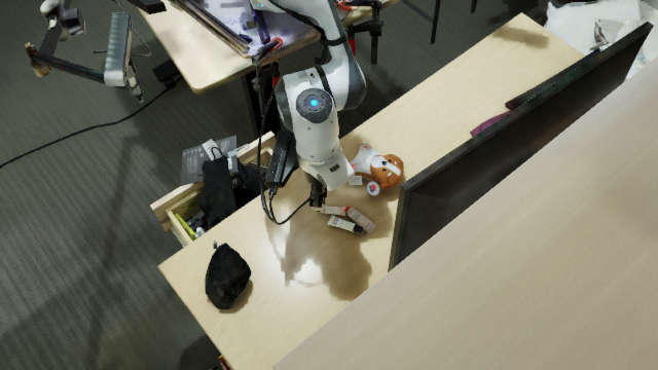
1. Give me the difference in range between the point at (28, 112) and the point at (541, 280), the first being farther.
Roughly 2.09 meters
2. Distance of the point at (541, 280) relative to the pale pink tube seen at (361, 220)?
Roughly 0.89 meters
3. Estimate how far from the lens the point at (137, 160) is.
Roughly 2.45 meters
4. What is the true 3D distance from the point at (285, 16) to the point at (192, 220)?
Roughly 0.61 meters
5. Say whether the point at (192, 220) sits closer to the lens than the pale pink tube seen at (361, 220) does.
No
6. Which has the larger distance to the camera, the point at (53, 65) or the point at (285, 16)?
The point at (285, 16)
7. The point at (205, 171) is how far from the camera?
Roughly 1.57 meters
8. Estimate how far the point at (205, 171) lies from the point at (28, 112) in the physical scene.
Roughly 1.44 meters
